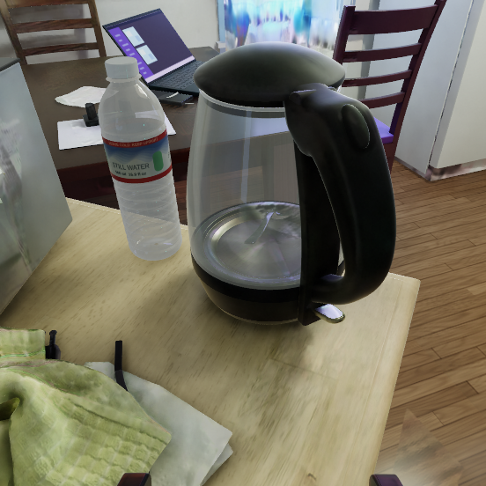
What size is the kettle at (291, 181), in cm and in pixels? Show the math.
Physical size ≈ 22.4 cm
Opposite edges: (291, 43), (291, 322)
Size in the image = 322 − 43 = 279 px
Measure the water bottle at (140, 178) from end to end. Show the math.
Physical size ≈ 18.3 cm
Opposite edges: (125, 78), (154, 260)
Size in the image = √((154 − 125)² + (260 − 78)²) = 184 px
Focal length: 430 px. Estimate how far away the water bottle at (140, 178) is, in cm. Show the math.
Depth = focal length × physical size / size in the image = 430 × 18.3 / 184 = 42.8 cm
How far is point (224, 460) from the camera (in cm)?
31.4
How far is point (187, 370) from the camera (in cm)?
38.6
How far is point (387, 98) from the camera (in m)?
1.791
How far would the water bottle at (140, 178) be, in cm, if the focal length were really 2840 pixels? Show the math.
Depth = focal length × physical size / size in the image = 2840 × 18.3 / 184 = 282.5 cm
